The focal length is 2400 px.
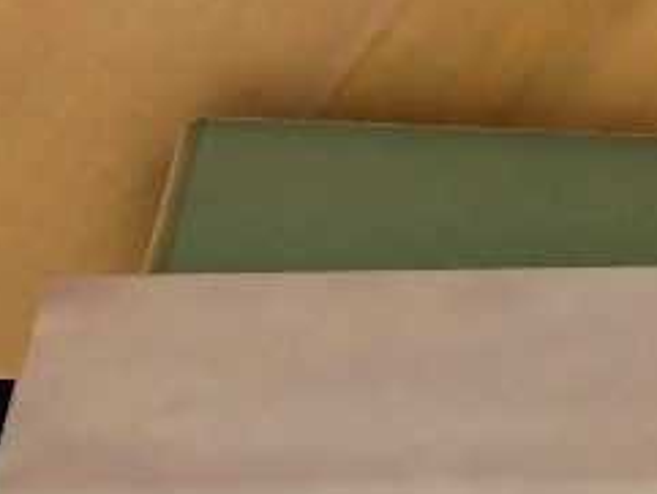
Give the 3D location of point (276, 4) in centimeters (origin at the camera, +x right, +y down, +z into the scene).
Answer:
(-0.3, -1.3, 13.3)

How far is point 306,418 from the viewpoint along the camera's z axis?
72 millimetres

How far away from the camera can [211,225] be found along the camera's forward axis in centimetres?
12.3

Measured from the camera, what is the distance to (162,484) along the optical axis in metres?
0.069

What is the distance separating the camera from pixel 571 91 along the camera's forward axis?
0.134 m

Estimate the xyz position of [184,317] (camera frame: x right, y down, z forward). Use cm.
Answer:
(-0.5, 0.2, 7.7)

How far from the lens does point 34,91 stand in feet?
0.448

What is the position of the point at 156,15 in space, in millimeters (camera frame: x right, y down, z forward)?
(-10, -13, 134)

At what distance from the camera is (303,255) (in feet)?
0.393

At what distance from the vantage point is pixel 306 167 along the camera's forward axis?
12.9cm

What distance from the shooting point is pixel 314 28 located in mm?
134

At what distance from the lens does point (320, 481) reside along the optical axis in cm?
6.9
